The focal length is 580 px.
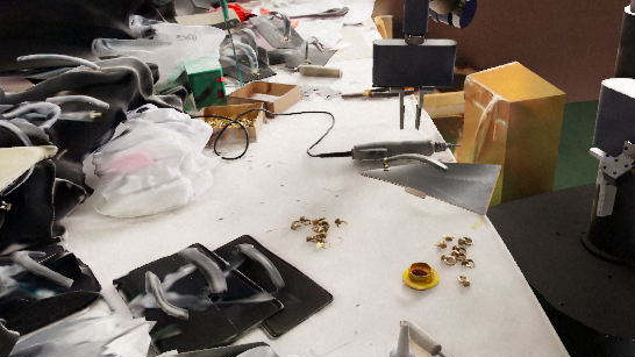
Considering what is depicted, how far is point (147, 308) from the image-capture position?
32.38 inches

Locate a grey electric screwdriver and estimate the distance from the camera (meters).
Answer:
(368, 148), 1.172 meters

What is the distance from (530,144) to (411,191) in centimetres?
104.8

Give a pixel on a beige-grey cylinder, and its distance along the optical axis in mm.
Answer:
[321, 71], 1669 mm

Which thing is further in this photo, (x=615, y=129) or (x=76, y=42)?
(x=76, y=42)

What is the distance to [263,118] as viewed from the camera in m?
1.41

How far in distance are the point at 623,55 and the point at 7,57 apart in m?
1.65

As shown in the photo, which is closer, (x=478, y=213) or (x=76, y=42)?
(x=478, y=213)

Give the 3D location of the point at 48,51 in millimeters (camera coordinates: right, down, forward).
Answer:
(-783, -369, 1687)

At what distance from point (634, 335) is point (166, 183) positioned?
98.0 centimetres

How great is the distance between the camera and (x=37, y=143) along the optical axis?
101.2cm

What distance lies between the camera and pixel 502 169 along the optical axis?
6.301ft

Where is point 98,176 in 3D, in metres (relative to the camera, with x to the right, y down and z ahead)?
(-0.410, -0.004, 1.086)

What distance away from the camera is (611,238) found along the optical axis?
1.37 meters

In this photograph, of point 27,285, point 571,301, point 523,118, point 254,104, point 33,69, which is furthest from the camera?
point 523,118

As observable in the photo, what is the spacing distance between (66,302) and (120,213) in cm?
26.0

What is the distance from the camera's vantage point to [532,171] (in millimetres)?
1943

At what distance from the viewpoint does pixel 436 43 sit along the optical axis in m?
1.10

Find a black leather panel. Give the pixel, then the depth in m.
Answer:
(443, 184), 1.025 m

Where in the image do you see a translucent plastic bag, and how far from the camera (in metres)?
(157, 159), 1.105 metres

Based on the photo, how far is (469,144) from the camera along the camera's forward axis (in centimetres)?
213.1
